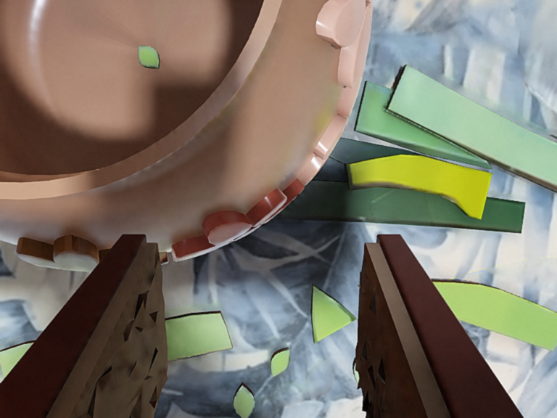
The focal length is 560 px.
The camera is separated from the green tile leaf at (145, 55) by twenty-seven centimetres.
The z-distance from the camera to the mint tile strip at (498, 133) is twenty-eight centimetres.
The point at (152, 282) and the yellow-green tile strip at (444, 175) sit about twenty-three centimetres from each other.
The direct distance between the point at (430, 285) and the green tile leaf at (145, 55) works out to twenty-three centimetres.
